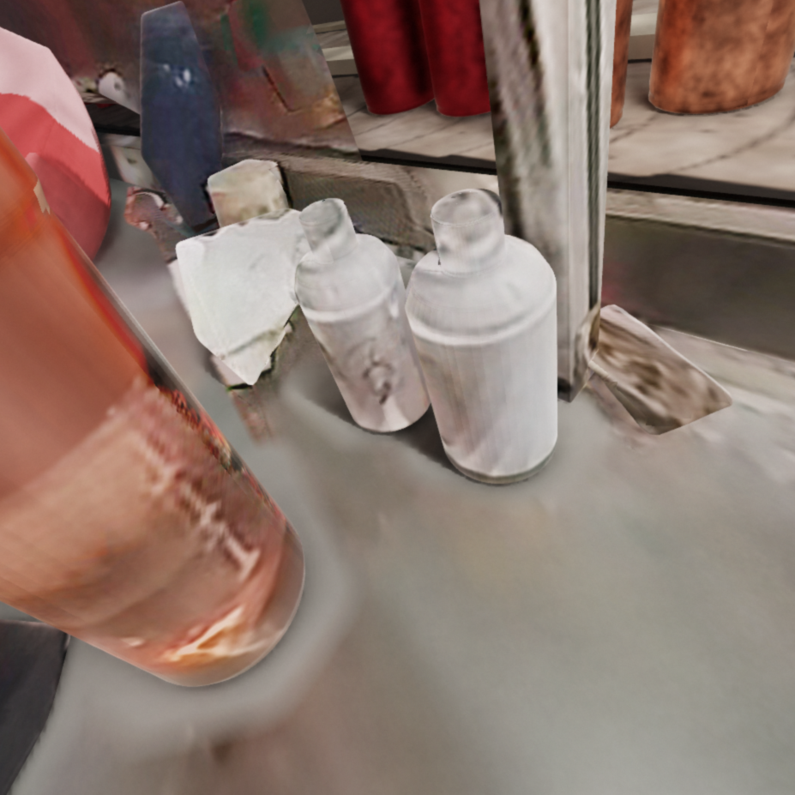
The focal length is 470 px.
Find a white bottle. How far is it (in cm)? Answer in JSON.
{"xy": [468, 321], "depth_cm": 15.3}
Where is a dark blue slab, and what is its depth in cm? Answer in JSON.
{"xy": [165, 93], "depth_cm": 45.2}
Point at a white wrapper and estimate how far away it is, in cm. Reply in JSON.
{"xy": [231, 258], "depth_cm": 31.7}
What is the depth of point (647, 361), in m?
0.225
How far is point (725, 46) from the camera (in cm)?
28.1
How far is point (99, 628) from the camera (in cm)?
13.4
